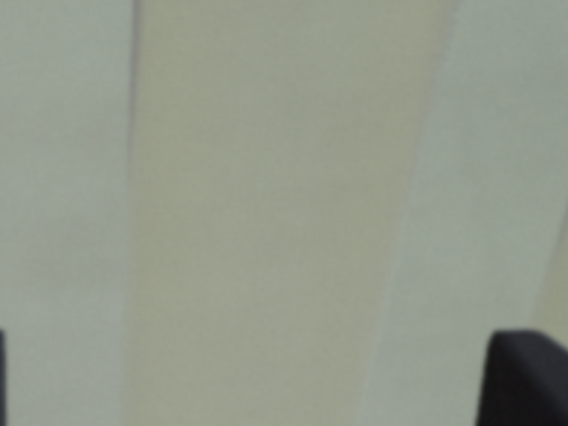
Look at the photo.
Input: Am I right that the point at (447, 270) is closer to the camera than the clear empty test tube near (239, 343), or not? Reply YES or NO.
Output: NO
Input: How far is the point at (427, 331) from where the picture was taken (cm)? Leave out the unit.
Output: 32.5
Input: 70 centimeters: is the point at (36, 73) farther than that from the camera? Reply YES or NO.
Output: NO
Input: What's the range from the camera to the point at (543, 108) (cm)? Leave out the unit.
Output: 35.1
